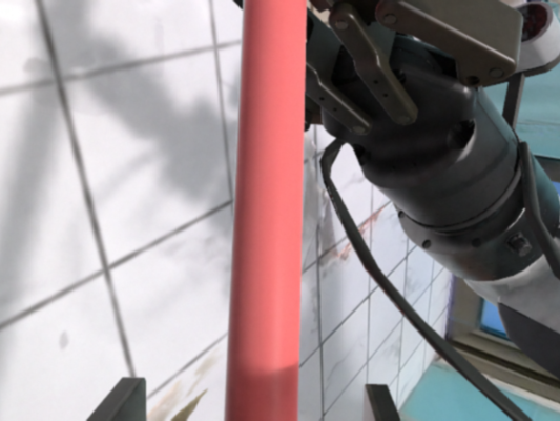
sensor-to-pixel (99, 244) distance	0.39 m
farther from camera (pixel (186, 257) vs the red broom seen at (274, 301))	pixel (186, 257)
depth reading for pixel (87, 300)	0.40 m
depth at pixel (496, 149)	0.24 m
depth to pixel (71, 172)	0.36 m
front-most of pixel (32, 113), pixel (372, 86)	pixel (372, 86)
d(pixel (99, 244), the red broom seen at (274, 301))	0.27 m
